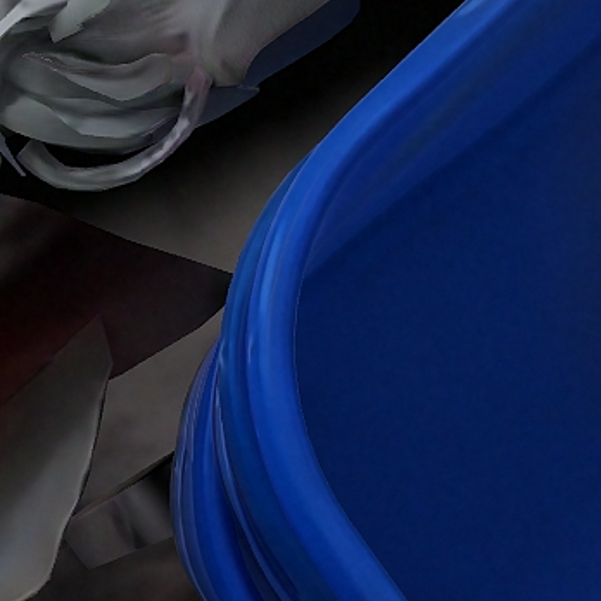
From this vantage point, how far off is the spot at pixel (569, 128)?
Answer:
Estimated at 905 millimeters.
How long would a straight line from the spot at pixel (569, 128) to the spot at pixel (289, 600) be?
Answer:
Best guess: 293 millimeters.
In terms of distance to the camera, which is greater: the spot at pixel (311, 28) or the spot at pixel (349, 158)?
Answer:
The spot at pixel (311, 28) is the farther one.
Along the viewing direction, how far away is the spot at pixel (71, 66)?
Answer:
Looks like 713 millimeters.
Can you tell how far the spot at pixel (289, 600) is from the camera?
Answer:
It's roughly 732 millimeters from the lens.
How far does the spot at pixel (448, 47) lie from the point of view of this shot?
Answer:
The spot at pixel (448, 47) sits about 675 millimeters away.
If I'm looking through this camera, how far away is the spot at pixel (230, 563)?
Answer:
755 millimeters or so.
